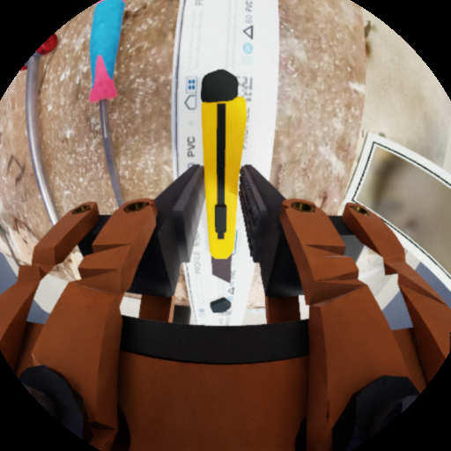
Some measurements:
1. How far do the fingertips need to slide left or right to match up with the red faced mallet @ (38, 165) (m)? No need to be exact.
left by 0.24 m
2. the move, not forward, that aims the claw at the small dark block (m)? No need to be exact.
right by 0.00 m / down by 0.16 m
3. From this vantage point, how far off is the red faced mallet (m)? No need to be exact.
approximately 0.13 m
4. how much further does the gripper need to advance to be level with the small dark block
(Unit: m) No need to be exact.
approximately 0.02 m
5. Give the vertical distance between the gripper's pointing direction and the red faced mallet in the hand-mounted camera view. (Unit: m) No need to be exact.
up by 0.03 m
